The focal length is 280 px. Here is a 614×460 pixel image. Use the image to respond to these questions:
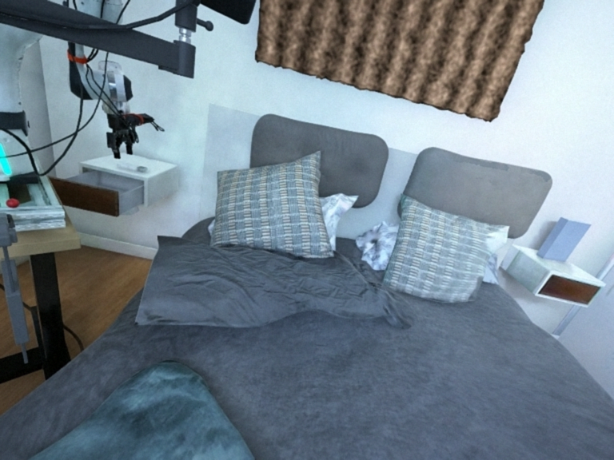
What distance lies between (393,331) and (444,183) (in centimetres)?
79.9

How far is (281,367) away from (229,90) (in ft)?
4.192

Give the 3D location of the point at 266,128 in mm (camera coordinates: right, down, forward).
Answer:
(-173, -438, 1198)

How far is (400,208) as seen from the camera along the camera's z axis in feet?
4.633

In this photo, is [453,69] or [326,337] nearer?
[326,337]

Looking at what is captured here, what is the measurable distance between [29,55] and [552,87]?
2459 millimetres

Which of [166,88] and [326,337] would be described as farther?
[166,88]

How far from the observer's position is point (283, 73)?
4.410ft

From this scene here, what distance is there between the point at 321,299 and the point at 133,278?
1262 mm

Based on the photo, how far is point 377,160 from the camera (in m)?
1.289

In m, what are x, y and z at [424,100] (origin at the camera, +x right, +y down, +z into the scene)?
(0.570, -0.628, 1.350)

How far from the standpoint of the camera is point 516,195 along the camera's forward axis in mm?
1372

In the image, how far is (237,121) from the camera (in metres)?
1.303

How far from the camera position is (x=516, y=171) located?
1.331 metres

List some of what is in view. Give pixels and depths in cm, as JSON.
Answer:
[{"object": "dark grey bedding", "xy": [204, 283], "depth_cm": 73.4}, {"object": "patterned pillow", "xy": [442, 254], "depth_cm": 116.5}, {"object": "plaid pillow", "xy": [255, 195], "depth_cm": 109.1}]

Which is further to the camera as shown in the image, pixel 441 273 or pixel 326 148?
pixel 326 148

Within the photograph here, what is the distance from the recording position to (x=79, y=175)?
3.989 feet

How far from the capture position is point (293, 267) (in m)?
0.961
